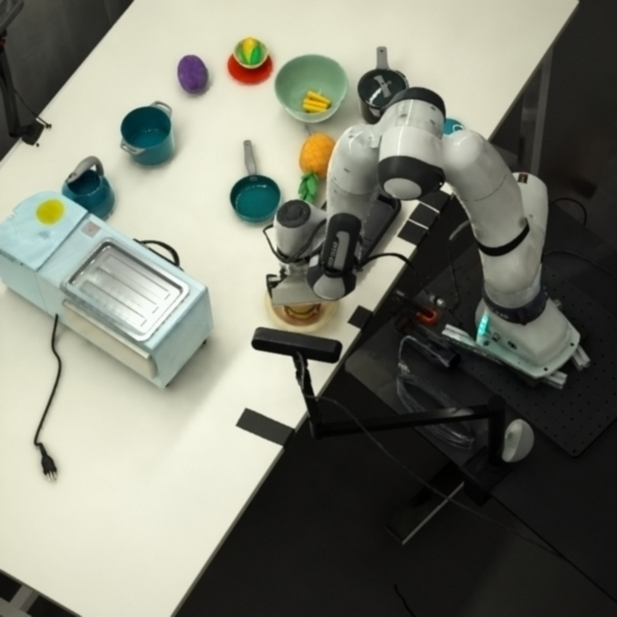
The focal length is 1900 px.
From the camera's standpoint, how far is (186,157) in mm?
4289

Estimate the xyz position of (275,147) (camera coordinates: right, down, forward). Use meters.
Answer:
(-0.073, -0.363, 4.290)

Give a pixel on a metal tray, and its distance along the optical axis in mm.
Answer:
(141, 292), 3892 mm

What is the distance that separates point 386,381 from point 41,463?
73.1 cm

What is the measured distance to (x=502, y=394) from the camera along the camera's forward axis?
3.895 m

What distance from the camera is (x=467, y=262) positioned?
4.070 metres

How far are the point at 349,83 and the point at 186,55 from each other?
1.236 feet

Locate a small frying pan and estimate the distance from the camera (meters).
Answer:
[251,195], 4.227 meters

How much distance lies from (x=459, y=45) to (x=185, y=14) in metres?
0.652

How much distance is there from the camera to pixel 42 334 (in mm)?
4082

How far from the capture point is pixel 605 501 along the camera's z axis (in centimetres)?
377.9

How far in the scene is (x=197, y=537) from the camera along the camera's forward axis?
150.90 inches

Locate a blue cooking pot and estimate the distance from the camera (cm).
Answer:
[148,129], 432.7 cm

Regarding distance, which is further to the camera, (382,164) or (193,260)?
(193,260)

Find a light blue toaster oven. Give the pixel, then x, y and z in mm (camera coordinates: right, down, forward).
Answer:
[39,251], at (-556, -119, 3937)

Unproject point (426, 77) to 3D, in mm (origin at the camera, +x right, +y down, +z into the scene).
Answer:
(270, -530, 4364)

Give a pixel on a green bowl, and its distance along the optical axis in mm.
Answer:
[291,83], 4329 mm

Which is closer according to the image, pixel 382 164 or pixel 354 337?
pixel 382 164

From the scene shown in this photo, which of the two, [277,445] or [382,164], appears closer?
[382,164]

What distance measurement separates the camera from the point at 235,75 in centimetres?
438.3

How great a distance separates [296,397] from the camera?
13.049 feet

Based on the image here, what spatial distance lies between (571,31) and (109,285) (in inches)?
79.22
